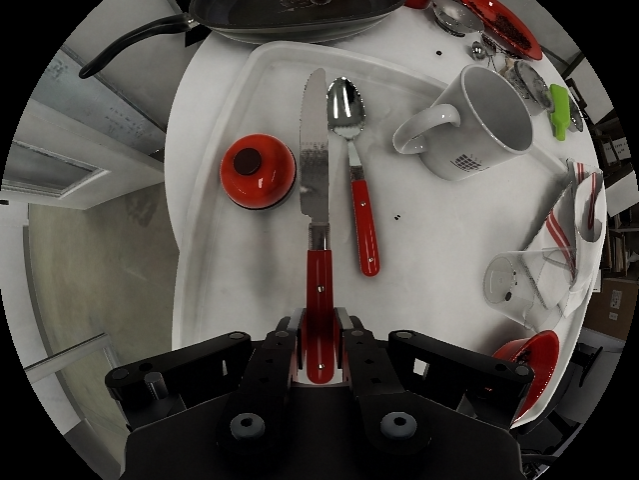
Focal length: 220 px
(1) Check the distance from my fingertips to the clear plastic container at 509,287. In inches, please. Roughly is fine.
Solution: 7 inches
(2) In the end effector frame, what up/down move lines me up with the white mug at 498,130, in inches? Roughly is fine.
Solution: Up 6 inches
(3) What translation of the gripper, in its own frame, lands the fingertips on the red handled spoon at 345,113, in inches? Roughly is fine.
Solution: Right 1 inch, up 7 inches, forward 3 inches
